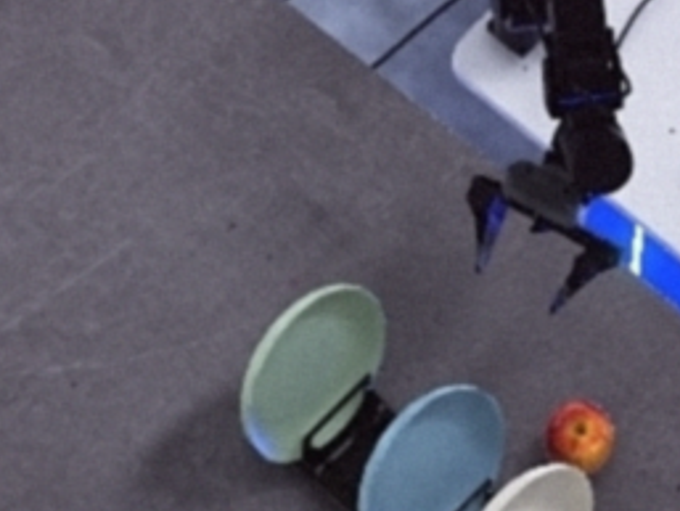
### How far off is the black plate rack at (371, 419) from whoever took this picture? Give it in metres. Just the number.
4.48

### What's the depth to the spot at (218, 128)? Give it in metres. Just the number.
4.63

### I want to know how far the black plate rack at (371, 419) is from the spot at (580, 499). Give it in metres. Just the number.
0.24

